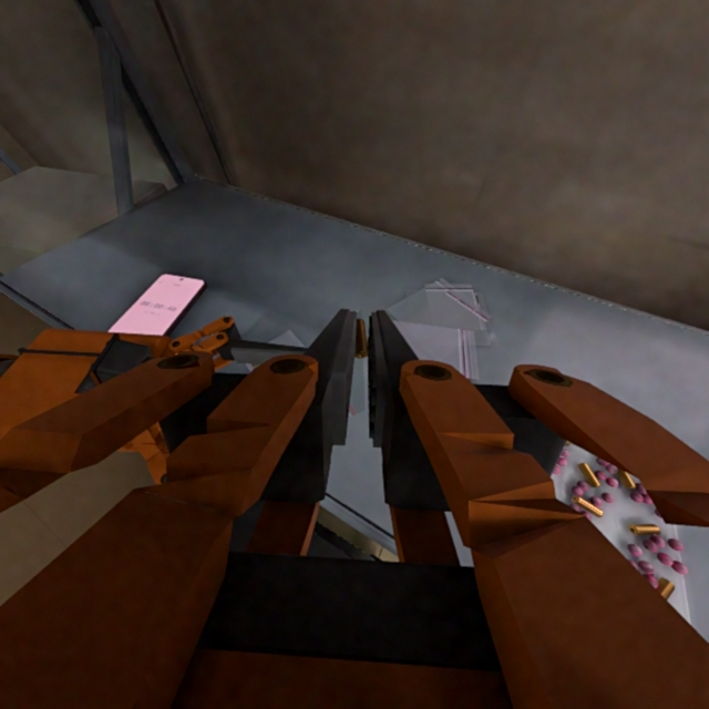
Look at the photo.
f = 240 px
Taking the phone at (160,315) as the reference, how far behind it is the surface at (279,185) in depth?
36.9 centimetres.

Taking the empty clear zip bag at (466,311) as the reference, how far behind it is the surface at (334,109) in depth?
16.3 centimetres.

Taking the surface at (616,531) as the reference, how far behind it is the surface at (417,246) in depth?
20.5 centimetres.

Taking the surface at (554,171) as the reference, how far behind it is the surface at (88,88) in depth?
35.1 centimetres.

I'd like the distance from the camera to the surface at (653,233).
40.0 centimetres.

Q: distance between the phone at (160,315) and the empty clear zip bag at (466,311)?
40.6 centimetres.

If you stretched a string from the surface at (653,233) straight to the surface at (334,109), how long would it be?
61.9 centimetres.

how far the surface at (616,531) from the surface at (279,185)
90.2 centimetres.

